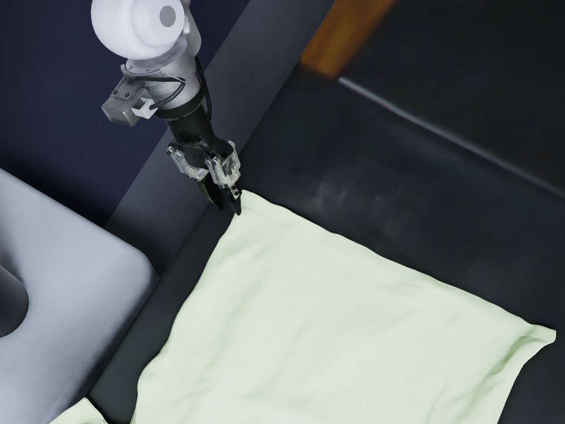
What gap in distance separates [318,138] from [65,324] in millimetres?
683

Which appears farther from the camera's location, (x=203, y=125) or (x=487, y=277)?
(x=487, y=277)

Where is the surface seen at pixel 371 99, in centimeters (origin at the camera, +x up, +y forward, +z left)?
(16.5, 112.3, -13.0)

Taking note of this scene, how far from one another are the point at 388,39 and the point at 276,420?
0.580m

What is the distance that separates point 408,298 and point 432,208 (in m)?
0.136

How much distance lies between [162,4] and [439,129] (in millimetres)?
476

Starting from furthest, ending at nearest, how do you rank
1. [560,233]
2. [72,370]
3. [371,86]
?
[72,370] → [371,86] → [560,233]

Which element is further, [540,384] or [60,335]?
[60,335]

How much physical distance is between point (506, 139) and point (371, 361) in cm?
38.0

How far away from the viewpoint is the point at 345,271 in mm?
1031

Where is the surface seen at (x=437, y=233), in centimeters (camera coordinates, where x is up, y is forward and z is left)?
(-2.9, 105.2, -21.2)

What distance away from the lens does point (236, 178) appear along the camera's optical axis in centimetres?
96.9

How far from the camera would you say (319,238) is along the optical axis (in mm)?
1045

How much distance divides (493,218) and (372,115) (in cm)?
22.6

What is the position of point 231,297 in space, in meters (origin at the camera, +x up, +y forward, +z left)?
(-0.113, 1.019, 0.068)

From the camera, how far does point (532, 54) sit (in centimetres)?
115.2

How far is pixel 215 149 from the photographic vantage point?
0.929m

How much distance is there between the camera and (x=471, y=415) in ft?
3.128

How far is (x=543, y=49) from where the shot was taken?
3.790ft

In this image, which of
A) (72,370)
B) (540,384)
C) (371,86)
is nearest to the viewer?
(540,384)

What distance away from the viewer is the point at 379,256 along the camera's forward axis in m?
1.038

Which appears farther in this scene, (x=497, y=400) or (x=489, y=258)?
(x=489, y=258)

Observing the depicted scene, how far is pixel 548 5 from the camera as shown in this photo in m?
1.182
